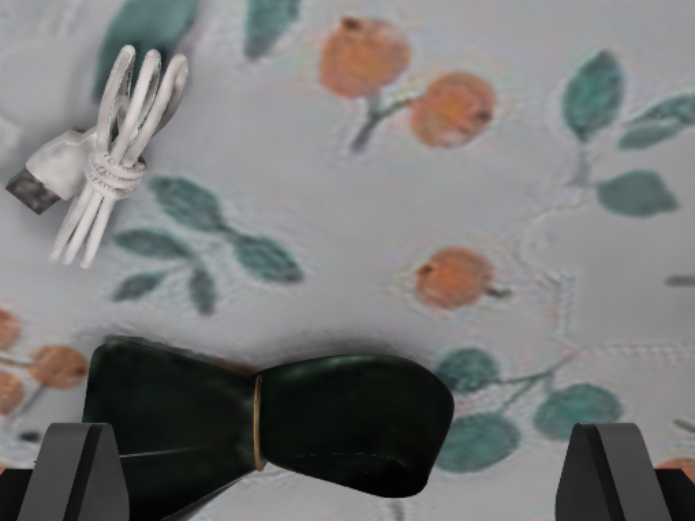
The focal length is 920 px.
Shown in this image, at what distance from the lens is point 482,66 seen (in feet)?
0.79

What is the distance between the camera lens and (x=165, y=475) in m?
0.30

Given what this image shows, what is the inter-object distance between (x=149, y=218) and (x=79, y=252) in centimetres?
2.6

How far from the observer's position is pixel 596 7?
231 mm

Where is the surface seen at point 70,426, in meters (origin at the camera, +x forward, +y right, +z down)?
(0.111, -0.033, 0.020)

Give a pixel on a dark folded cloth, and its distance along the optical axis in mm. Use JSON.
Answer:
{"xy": [191, 427], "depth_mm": 291}

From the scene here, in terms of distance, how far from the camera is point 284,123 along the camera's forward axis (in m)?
0.25

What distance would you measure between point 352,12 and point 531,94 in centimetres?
5.3

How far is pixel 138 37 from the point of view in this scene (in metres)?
0.23

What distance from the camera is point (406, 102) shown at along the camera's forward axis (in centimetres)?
24.8

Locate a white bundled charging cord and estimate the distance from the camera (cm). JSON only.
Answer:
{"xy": [64, 165], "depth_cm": 24.7}

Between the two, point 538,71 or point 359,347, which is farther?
point 359,347

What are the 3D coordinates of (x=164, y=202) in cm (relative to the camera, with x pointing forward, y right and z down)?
(26.9, -5.3, -1.7)

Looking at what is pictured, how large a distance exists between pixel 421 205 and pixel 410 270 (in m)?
0.03

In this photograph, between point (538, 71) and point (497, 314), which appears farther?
point (497, 314)

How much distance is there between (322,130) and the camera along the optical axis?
0.25 metres

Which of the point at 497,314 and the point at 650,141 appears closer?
the point at 650,141

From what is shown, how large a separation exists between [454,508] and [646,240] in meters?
0.14

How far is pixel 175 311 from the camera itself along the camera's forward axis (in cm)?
29.7
